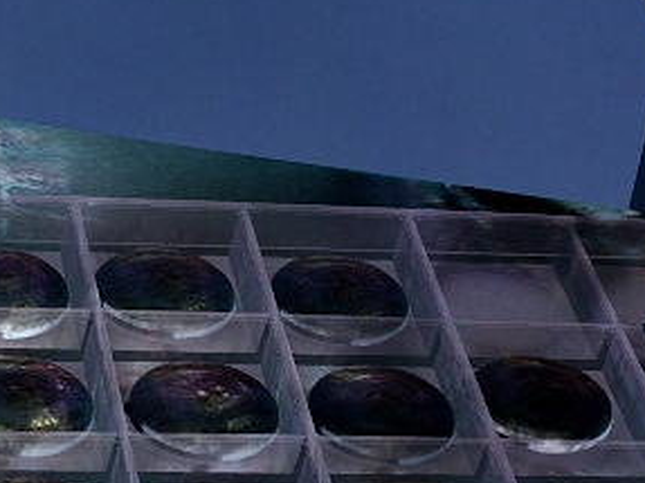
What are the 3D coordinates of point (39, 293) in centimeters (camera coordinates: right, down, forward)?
(-8.7, 1.6, 89.4)

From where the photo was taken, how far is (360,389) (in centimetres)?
87.5

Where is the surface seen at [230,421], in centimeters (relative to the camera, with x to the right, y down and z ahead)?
(-2.7, 5.3, 85.1)

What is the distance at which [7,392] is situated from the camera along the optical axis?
84.5 centimetres

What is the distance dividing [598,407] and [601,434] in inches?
0.41

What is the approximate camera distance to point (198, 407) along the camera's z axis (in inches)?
33.60

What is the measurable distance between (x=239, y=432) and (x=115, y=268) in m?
0.090

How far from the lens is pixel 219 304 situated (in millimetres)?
906

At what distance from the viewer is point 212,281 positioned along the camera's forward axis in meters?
0.915

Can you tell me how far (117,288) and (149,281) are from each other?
0.010m

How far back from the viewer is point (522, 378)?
0.893 metres

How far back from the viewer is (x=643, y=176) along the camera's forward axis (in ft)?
4.247

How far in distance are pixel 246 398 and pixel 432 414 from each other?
57 millimetres

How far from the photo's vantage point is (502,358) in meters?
0.905

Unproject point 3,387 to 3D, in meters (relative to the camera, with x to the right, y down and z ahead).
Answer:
(-0.093, 0.043, 0.846)

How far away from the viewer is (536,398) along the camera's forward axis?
88.4 centimetres

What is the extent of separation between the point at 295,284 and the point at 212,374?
0.206ft
